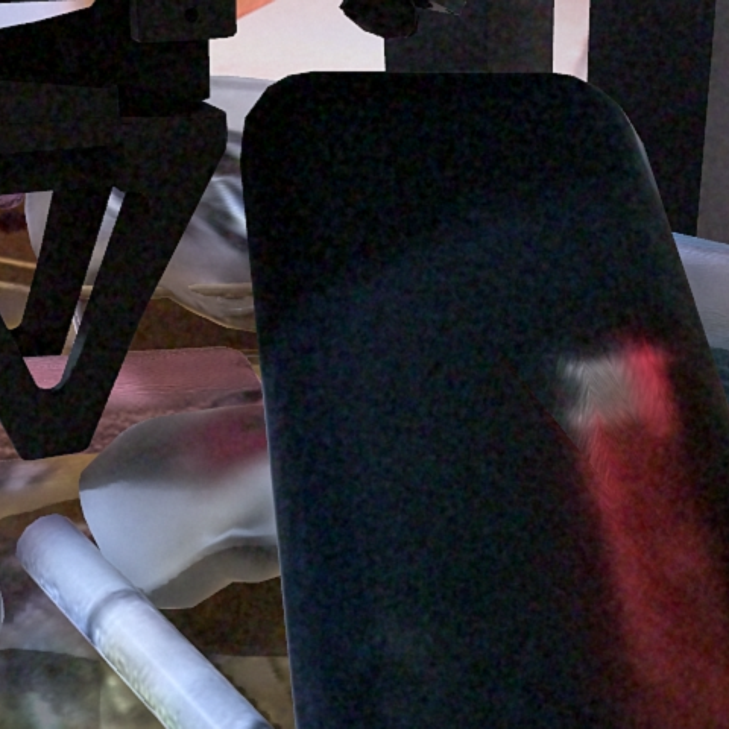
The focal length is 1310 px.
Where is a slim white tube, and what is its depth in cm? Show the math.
Pixel: (160, 664)
Edges: (111, 666), (163, 615)
Size in the image = √((163 - 111)² + (666 - 615)²) = 73 px
Real size ≈ 1.4 cm
Depth = focal length × real size / size in the image = 1310 × 1.4 / 73 = 25.1 cm
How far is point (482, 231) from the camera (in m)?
0.245
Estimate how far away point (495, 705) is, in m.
0.197
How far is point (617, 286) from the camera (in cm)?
23.9
